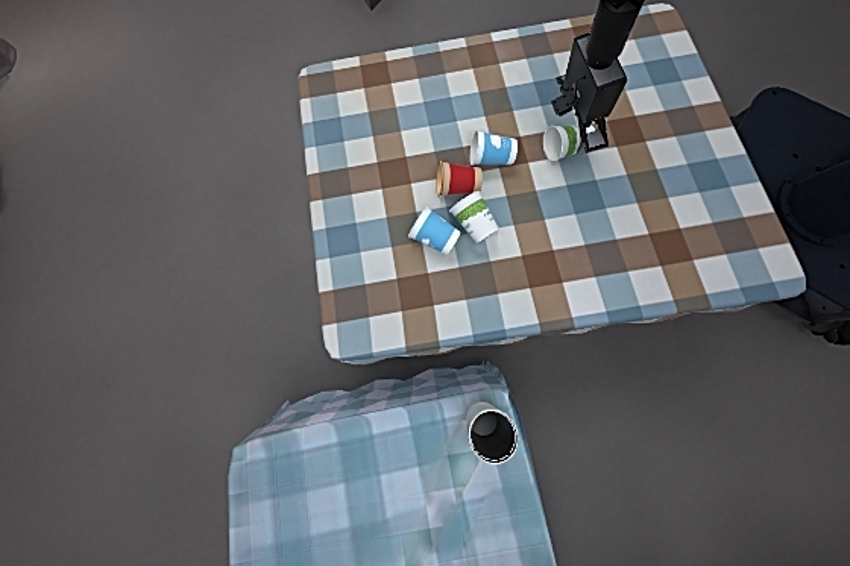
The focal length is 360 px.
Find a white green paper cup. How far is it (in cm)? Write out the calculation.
Location: (468, 211)
Endpoints: (463, 198), (488, 236)
Span in the image = sqrt((488 - 463)^2 + (236 - 198)^2) = 45 px
True span ≈ 8.4 cm
Depth = focal length * true span / span in the image = 360 * 8.4 / 45 = 67.2 cm
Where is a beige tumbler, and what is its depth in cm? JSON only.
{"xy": [483, 430], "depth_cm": 69.1}
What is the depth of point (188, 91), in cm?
137.8
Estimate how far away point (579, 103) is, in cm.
57.4
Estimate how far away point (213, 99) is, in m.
1.364
